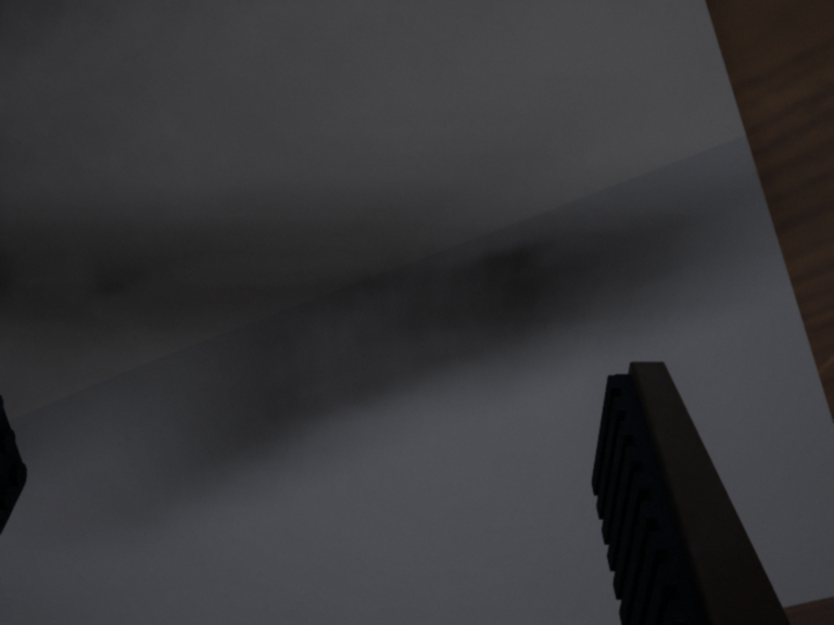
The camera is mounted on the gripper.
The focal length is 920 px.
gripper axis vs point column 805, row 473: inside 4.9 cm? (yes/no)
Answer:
No
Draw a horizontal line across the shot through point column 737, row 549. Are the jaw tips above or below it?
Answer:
Above
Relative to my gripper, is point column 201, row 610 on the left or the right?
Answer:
Left
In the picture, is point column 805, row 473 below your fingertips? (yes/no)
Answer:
Yes
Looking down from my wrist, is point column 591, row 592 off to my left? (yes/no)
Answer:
No
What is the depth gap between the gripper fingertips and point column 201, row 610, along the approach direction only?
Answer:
Roughly 4.6 cm
